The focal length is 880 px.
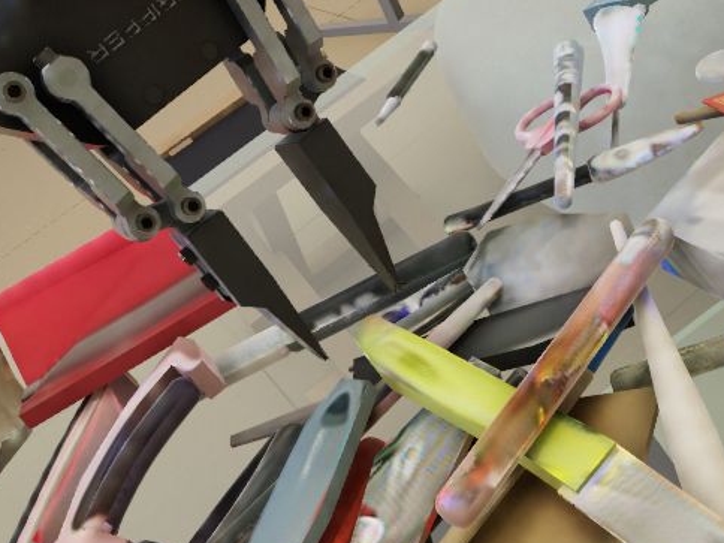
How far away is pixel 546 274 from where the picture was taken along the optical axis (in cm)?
30.4

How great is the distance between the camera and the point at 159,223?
0.243 metres

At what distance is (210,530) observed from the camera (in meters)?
0.285

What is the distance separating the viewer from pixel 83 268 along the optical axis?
1.280ft

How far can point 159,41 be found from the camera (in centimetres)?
23.9

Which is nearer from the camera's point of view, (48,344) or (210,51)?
(210,51)

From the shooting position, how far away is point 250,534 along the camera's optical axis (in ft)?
0.857

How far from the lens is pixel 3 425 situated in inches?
15.03

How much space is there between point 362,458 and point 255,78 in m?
0.120

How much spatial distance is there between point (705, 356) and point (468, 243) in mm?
107

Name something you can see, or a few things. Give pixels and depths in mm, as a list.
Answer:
- mottled rod (503, 446): 219 mm
- knife (681, 530): 199 mm

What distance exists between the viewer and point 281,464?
28.9cm

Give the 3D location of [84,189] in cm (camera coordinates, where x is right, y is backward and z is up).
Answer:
(-7.8, -25.2, 2.3)

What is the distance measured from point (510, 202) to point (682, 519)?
0.560 feet

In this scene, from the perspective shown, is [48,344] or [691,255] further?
[48,344]

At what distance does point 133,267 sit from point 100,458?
0.099 m

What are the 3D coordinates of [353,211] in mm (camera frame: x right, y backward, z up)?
(-2, -270, 18)

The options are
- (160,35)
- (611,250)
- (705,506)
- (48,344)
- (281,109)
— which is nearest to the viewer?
(705,506)
